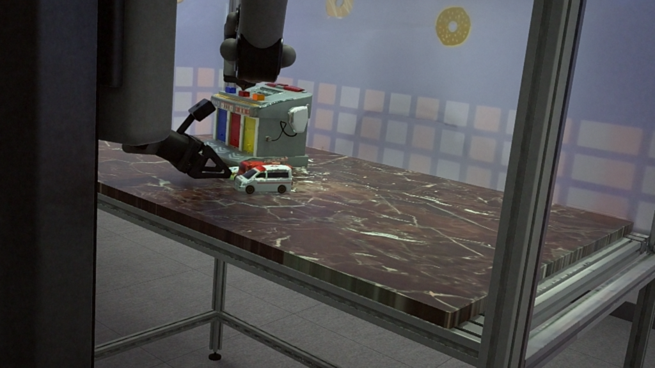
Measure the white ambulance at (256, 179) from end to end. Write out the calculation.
Real span ≈ 10.5 cm
Opposite edges: (234, 180), (291, 178)
Span in the image = sqrt((291 - 234)^2 + (180 - 178)^2) = 57 px
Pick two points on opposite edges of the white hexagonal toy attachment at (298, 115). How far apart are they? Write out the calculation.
Real span ≈ 5.7 cm
Opposite edges: (298, 106), (298, 132)
Span in the image = 132 - 106 = 26 px
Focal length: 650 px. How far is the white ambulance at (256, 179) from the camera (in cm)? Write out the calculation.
Distance = focal length * real span / span in the image = 650 * 10.5 / 57 = 119.7 cm
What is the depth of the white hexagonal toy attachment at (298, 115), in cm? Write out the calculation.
Distance = focal length * real span / span in the image = 650 * 5.7 / 26 = 142.5 cm
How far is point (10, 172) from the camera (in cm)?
76.7
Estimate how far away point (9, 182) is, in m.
0.770
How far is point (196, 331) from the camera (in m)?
2.293
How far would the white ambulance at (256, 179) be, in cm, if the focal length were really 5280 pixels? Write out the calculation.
Distance = focal length * real span / span in the image = 5280 * 10.5 / 57 = 972.6 cm
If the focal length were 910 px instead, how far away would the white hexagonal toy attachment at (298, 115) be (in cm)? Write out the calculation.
Distance = focal length * real span / span in the image = 910 * 5.7 / 26 = 199.5 cm
